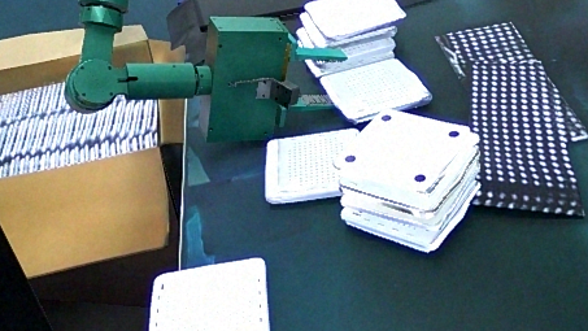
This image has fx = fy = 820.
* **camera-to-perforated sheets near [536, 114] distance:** 1.006m
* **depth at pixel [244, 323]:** 0.795m
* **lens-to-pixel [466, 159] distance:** 0.863m
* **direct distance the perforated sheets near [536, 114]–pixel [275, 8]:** 0.509m
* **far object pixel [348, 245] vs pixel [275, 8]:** Pixel [275, 8]
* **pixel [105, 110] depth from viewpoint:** 1.567m
